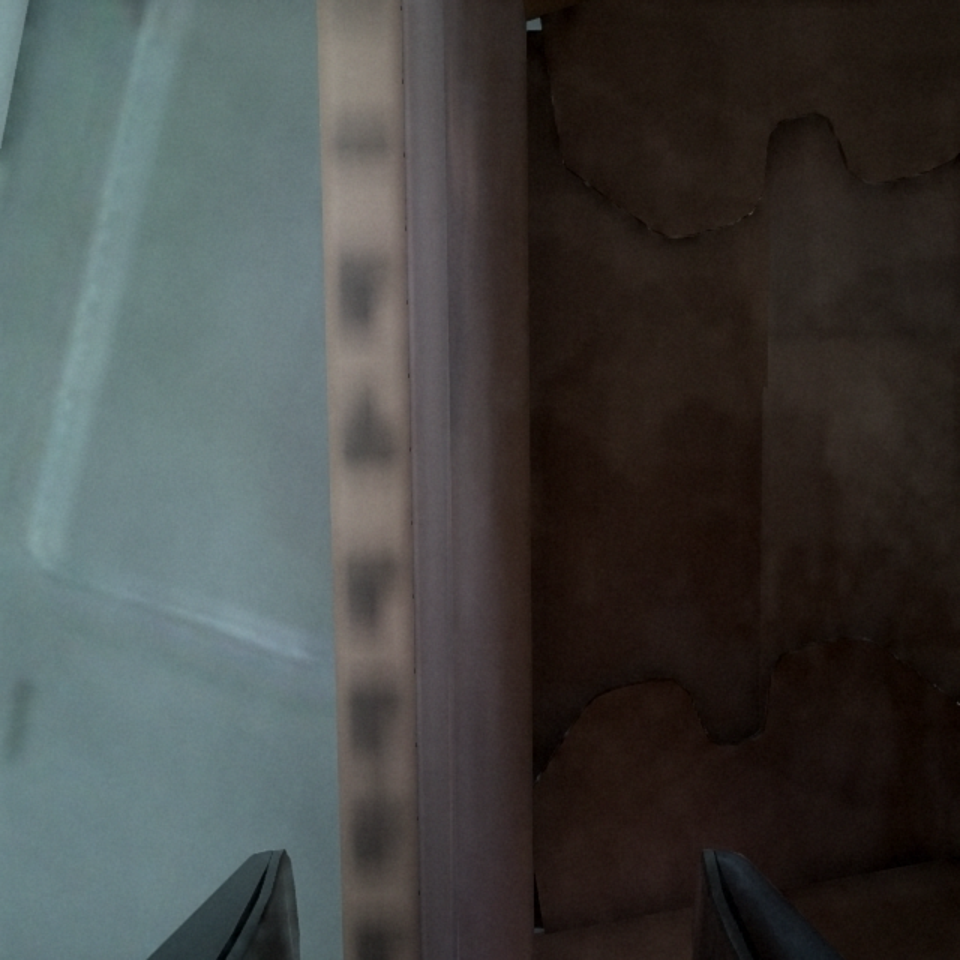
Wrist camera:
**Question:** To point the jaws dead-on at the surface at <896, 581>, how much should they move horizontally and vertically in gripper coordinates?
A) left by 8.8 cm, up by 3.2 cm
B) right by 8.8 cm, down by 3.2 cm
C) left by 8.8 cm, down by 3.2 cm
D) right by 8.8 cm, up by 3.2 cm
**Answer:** B) right by 8.8 cm, down by 3.2 cm

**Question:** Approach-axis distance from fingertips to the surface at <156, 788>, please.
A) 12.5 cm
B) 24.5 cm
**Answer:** A) 12.5 cm

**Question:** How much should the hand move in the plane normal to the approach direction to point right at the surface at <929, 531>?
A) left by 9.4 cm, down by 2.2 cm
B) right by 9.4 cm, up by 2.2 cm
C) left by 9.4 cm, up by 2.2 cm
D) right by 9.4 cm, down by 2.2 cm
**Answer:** D) right by 9.4 cm, down by 2.2 cm

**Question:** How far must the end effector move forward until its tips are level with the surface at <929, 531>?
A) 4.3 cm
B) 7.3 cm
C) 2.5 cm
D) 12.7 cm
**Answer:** D) 12.7 cm

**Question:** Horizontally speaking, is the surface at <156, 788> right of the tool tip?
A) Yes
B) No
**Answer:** B) No

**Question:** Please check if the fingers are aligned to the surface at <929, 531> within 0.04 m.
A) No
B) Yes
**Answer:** A) No

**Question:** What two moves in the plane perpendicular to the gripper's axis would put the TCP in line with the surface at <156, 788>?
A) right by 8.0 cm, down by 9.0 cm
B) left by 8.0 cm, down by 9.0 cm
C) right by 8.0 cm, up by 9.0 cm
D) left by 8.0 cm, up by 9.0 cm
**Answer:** B) left by 8.0 cm, down by 9.0 cm

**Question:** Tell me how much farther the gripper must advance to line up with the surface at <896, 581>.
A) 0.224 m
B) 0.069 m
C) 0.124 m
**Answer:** C) 0.124 m

